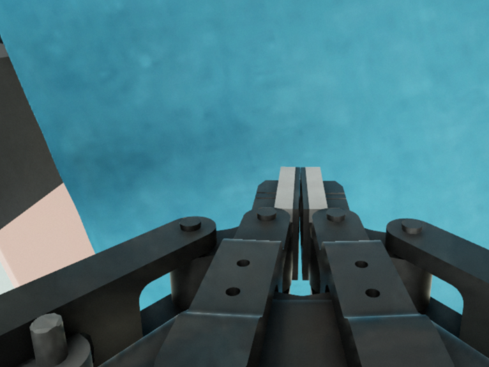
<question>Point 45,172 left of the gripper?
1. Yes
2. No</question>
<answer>1. Yes</answer>
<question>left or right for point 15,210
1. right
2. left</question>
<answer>2. left</answer>
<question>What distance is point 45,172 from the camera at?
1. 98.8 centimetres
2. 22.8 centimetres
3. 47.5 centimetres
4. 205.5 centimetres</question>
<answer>3. 47.5 centimetres</answer>
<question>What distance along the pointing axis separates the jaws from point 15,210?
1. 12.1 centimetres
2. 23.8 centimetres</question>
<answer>2. 23.8 centimetres</answer>
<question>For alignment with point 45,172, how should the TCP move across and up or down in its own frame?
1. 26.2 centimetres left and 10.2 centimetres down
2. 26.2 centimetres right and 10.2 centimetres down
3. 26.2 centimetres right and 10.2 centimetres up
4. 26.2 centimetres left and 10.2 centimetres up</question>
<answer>1. 26.2 centimetres left and 10.2 centimetres down</answer>
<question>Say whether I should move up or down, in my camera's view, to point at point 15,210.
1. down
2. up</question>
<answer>1. down</answer>
